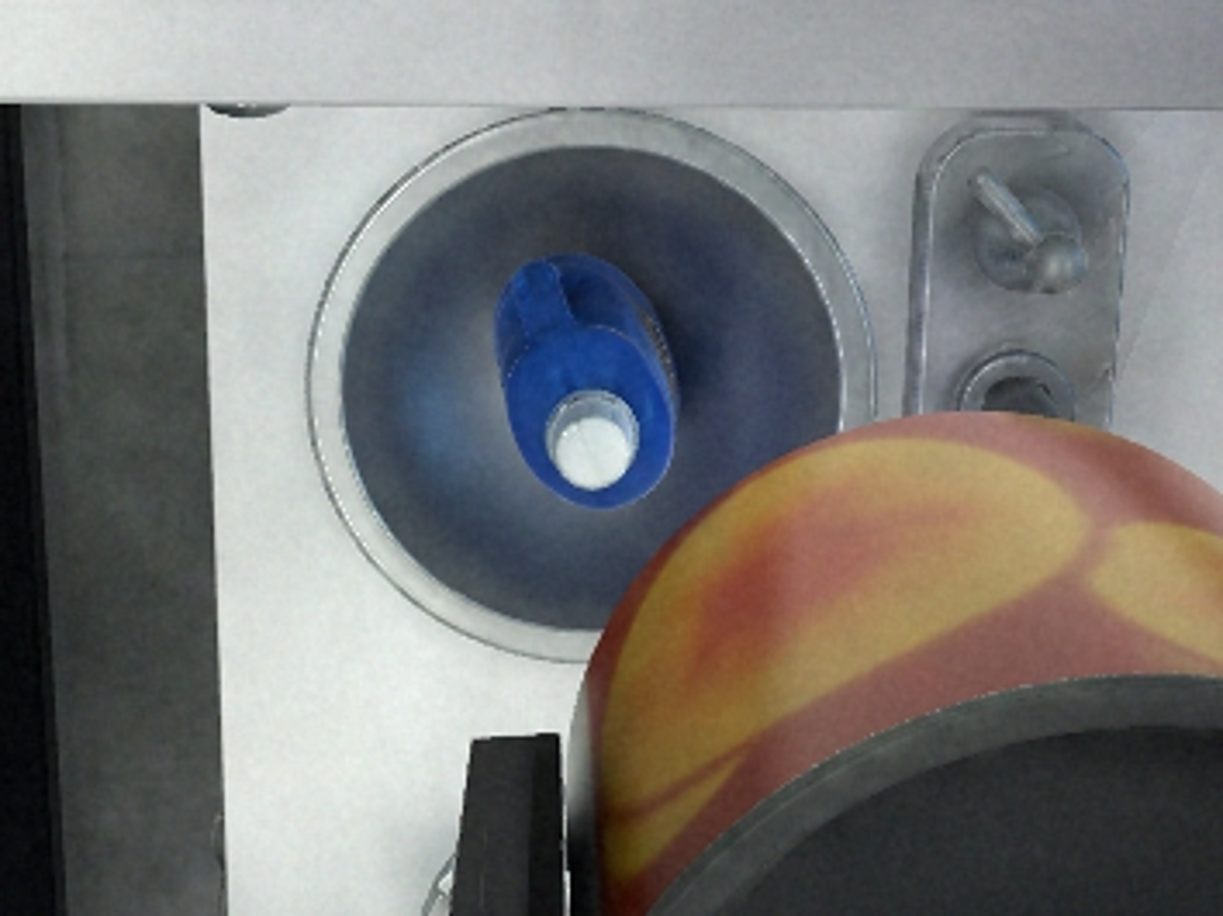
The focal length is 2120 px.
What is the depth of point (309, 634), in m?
0.640
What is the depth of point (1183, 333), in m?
0.609
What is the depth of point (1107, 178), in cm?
58.1
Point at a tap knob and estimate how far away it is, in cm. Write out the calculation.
Position in the image: (1045, 254)
Endpoints: (974, 232), (1077, 226)
Apparent span = √((1077 − 974)² + (232 − 226)²) = 103 px
Actual span ≈ 2.8 cm
Distance = focal length × actual span ÷ apparent span = 2120 × 2.8 ÷ 103 = 57.6 cm
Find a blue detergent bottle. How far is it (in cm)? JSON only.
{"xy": [602, 323], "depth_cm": 59.5}
